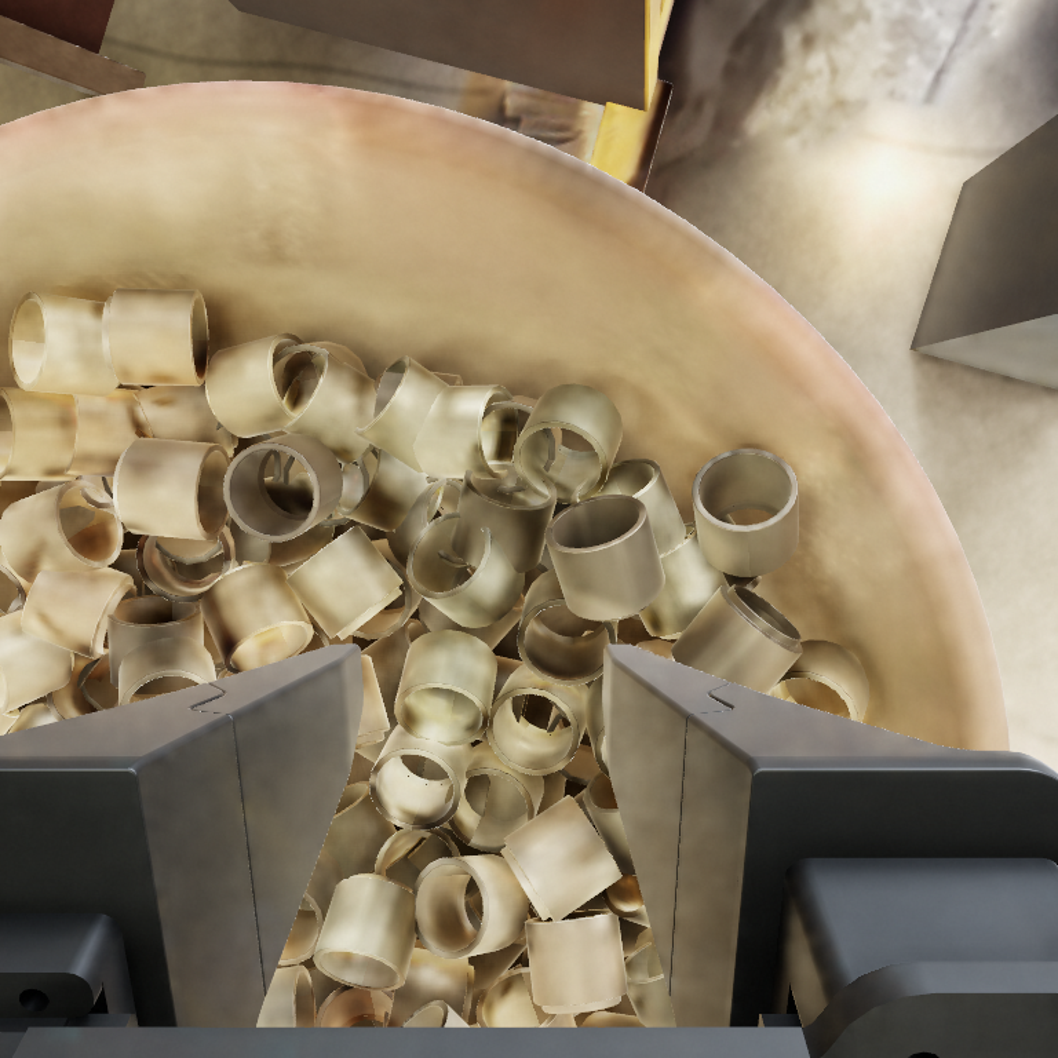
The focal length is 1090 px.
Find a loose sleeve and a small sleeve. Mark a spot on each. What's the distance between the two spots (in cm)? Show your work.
Loose sleeve: at (166, 491), depth ~ 28.2 cm
Small sleeve: at (590, 564), depth ~ 26.0 cm
Gap in the image plane ~ 11.0 cm
Depth gap = 28.2 - 26.0 = 2.2 cm
Distance = sqrt(gap in the image plane**2 + depth gap**2) = sqrt(11.0**2 + 2.2**2) = 11.2 cm
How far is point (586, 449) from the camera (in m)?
0.327
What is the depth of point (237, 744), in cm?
11.3
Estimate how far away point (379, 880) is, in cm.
30.0
